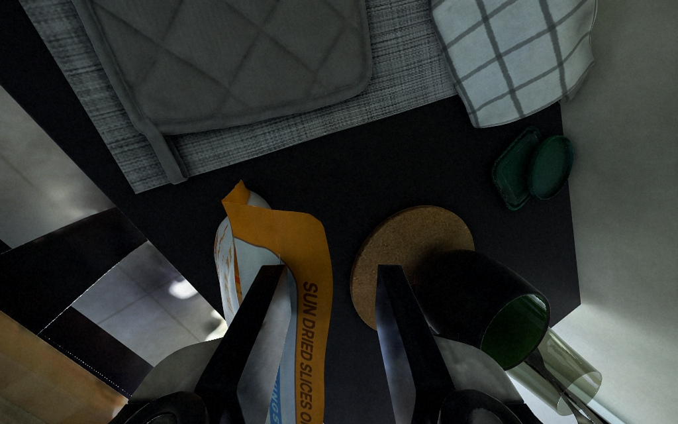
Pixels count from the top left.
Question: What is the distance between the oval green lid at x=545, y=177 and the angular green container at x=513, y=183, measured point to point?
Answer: 5.4 centimetres.

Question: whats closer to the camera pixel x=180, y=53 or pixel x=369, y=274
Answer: Pixel x=180, y=53.

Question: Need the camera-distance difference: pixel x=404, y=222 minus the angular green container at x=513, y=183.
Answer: -4.3 centimetres.

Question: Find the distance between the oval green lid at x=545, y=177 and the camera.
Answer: 33.3 centimetres.

